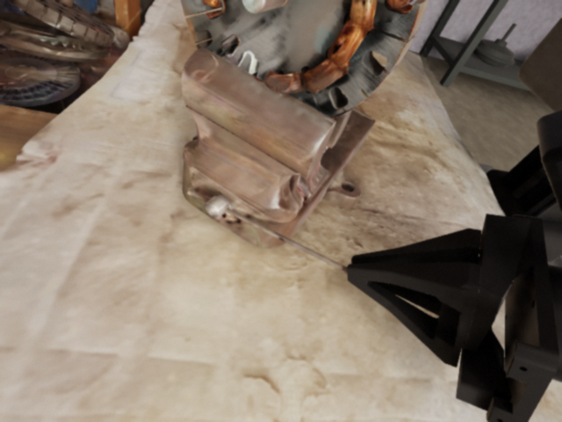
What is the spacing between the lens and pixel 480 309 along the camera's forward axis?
14.9 centimetres

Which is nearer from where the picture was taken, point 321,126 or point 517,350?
point 517,350

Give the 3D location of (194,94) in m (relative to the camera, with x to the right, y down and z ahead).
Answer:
(-0.059, -0.080, 0.210)

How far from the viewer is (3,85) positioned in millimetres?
445

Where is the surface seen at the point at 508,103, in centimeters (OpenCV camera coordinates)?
(125.1, -59.0, 168.3)

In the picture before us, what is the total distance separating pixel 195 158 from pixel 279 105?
0.092 meters

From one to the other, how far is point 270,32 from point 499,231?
0.178 meters

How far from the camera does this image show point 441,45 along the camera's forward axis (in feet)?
5.463

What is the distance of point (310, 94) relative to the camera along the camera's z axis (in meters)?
0.195

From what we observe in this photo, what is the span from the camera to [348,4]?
0.157 meters

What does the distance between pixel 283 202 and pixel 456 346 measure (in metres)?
0.141

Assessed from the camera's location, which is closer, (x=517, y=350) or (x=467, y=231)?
(x=517, y=350)

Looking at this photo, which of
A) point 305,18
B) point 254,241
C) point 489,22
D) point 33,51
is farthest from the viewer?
point 489,22

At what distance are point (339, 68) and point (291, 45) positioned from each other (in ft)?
0.114

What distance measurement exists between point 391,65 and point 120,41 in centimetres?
59.9

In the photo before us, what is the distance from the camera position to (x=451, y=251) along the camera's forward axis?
176mm

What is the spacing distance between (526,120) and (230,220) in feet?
6.306

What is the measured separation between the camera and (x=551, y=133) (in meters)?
0.116

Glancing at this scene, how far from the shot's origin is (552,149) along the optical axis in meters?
0.107

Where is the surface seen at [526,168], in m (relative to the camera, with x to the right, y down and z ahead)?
(0.433, -0.075, 0.541)

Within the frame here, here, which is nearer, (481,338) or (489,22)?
(481,338)

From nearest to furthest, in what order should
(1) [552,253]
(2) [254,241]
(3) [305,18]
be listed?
(3) [305,18] < (2) [254,241] < (1) [552,253]

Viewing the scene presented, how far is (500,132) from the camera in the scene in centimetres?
140.4
